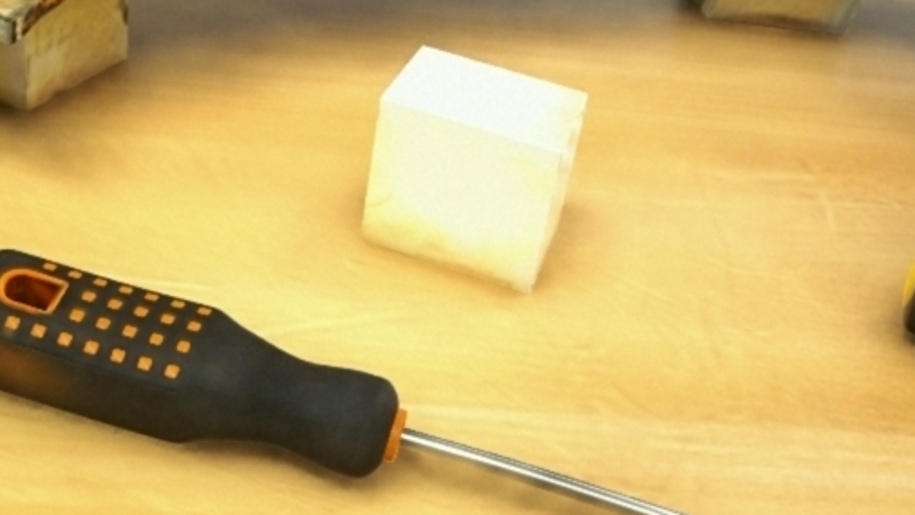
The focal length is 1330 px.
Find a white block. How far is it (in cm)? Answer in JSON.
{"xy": [469, 197], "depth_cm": 36.7}
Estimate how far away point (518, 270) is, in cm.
37.2
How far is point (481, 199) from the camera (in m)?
0.366
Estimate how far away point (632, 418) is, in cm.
33.4
